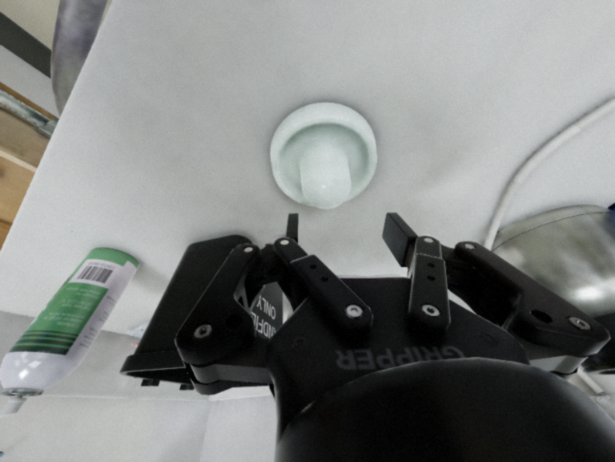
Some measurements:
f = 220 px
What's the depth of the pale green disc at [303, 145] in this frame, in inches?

8.0 inches

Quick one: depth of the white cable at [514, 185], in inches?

9.8 inches

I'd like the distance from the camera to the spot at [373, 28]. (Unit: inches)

6.0 inches

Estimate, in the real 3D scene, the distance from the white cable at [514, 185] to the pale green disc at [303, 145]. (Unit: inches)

9.5 inches

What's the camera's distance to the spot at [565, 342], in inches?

2.8 inches

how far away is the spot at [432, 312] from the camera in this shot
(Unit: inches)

2.9 inches

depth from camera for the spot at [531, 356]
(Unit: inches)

2.9 inches

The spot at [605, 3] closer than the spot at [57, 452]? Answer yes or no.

yes

